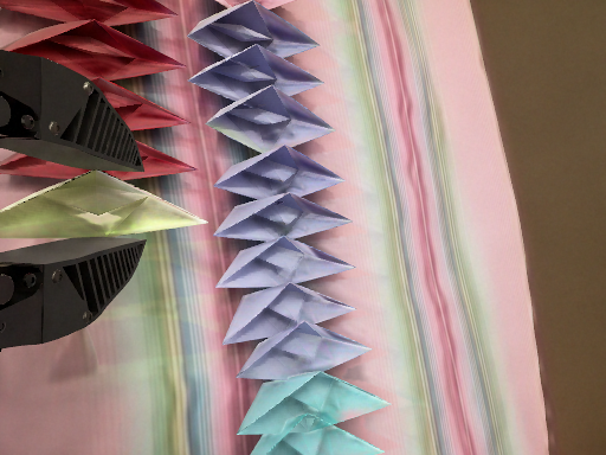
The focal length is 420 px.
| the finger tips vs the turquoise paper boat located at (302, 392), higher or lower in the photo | higher |
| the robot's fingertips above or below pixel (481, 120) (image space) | below |
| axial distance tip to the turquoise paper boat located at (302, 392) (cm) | 6.0 |
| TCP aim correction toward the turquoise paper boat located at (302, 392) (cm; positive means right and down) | (7.3, 10.3) |
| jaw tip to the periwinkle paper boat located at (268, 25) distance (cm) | 15.7 |
